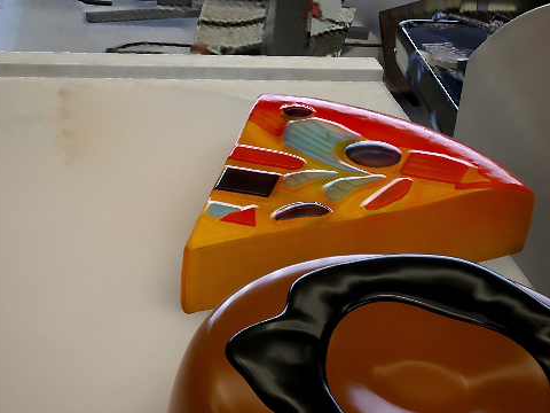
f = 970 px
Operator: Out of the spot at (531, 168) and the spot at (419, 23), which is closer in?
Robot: The spot at (531, 168).
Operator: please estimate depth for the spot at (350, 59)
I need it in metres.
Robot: 0.270 meters.
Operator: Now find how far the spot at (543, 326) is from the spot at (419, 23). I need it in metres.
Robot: 0.827 meters.
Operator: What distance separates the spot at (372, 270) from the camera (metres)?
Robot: 0.128 meters.
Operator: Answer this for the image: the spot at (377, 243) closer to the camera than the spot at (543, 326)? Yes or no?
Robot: No.
